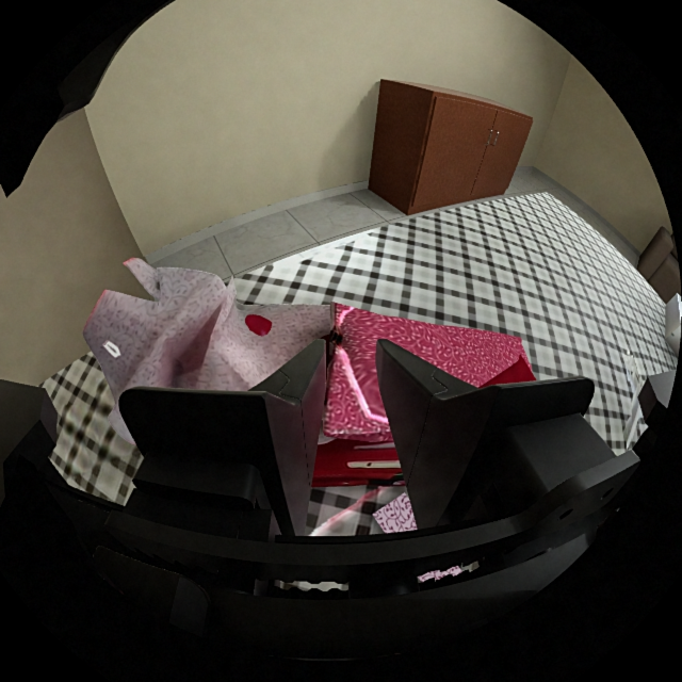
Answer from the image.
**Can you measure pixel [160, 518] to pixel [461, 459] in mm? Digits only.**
57

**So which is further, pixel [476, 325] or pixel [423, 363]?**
pixel [476, 325]

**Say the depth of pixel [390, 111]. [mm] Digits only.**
1346

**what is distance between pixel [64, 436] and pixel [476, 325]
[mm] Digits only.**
487

